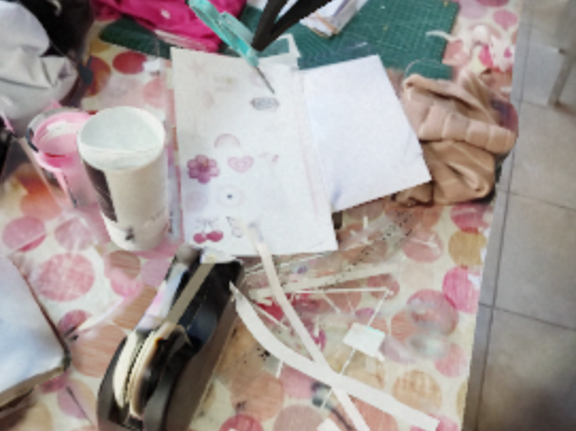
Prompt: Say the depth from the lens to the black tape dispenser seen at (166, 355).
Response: Around 563 mm.

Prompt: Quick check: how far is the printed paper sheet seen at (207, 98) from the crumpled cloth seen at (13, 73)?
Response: I get 232 mm.

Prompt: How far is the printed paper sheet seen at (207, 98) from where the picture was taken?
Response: Depth: 856 mm.

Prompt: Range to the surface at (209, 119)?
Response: Roughly 842 mm.

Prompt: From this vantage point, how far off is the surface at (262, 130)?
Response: Approximately 847 mm.

